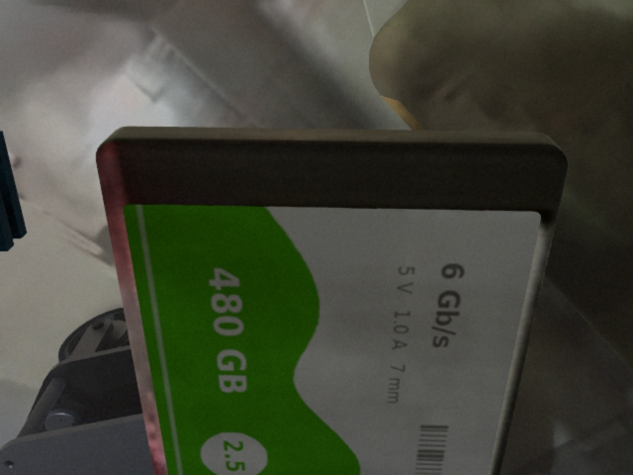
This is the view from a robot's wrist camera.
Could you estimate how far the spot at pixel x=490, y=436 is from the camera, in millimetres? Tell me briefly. From the lens, the spot at pixel x=490, y=436 is about 111 millimetres away.
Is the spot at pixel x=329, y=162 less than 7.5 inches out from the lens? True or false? True
